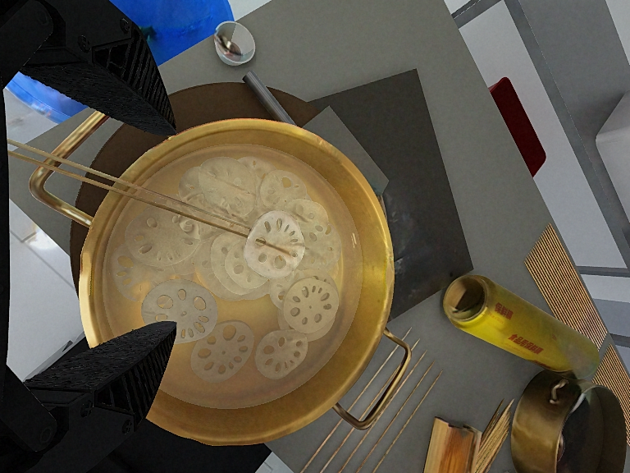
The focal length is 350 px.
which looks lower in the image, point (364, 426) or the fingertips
Point (364, 426)
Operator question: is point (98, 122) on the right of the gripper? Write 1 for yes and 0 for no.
0
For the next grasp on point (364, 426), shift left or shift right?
Right
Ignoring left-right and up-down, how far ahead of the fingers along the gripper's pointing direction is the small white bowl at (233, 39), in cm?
30.4 cm
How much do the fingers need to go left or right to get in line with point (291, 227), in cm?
2.3 cm right
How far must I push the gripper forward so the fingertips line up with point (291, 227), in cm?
20.5 cm
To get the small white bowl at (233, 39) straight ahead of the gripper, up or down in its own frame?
Up
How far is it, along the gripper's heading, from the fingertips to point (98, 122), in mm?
57 mm
